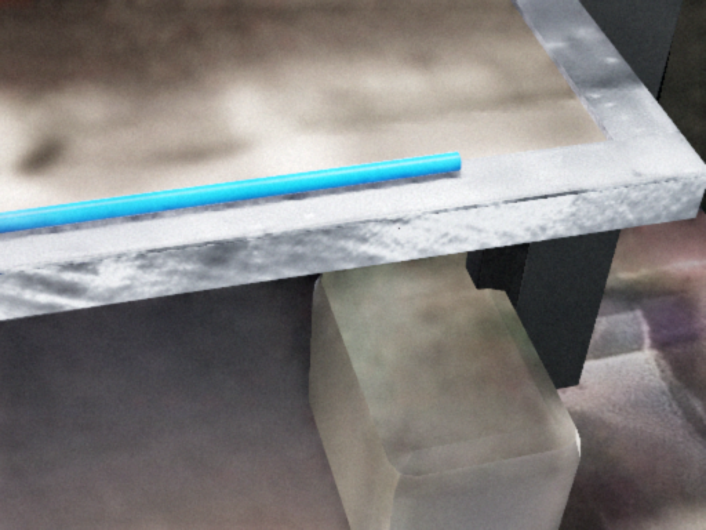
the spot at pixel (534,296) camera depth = 137.7 cm.
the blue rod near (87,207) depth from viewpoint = 80.0 cm.
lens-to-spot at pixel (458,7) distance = 104.3 cm.
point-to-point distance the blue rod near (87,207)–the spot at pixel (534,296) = 69.3 cm.
